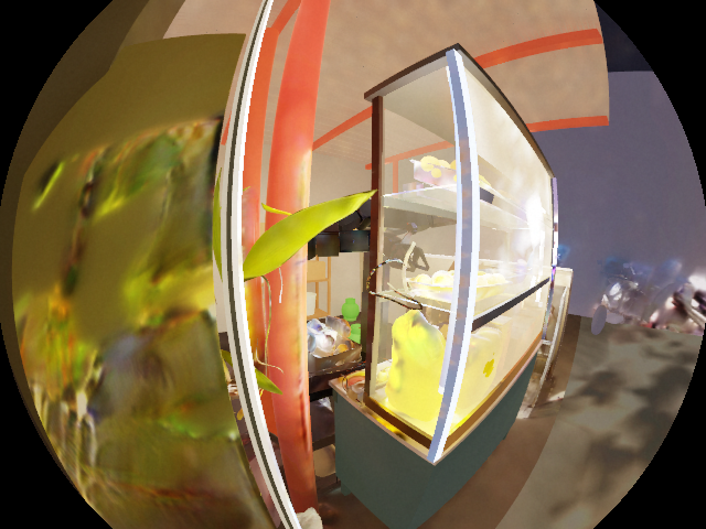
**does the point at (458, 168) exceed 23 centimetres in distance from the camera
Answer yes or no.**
yes

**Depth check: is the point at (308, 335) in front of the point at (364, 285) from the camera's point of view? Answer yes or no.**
yes

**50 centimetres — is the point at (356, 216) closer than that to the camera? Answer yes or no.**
no

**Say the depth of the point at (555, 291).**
168.2 centimetres

